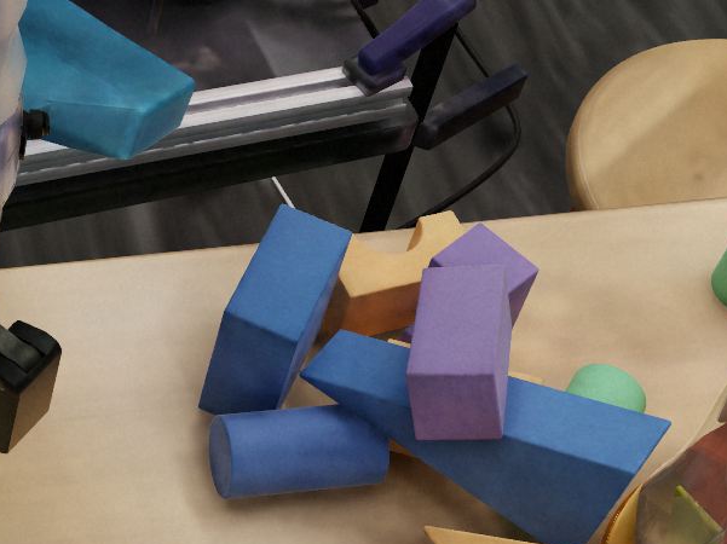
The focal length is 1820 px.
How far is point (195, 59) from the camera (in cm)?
106.6
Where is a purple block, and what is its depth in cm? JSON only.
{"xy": [471, 352], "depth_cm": 76.6}
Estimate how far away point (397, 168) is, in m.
1.15
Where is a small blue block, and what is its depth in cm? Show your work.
Position in the image: (310, 438)
Edges: (209, 458), (389, 440)
Size in the image = sqrt((389 - 209)^2 + (458 - 440)^2) = 181 px
Actual size: about 8.3 cm
Distance from the camera = focal length * actual size / size in the image = 1820 * 8.3 / 181 = 83.5 cm
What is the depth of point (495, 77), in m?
1.15
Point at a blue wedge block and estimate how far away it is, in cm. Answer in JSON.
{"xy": [536, 466], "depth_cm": 77.7}
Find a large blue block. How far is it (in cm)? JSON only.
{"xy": [264, 331], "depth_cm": 80.9}
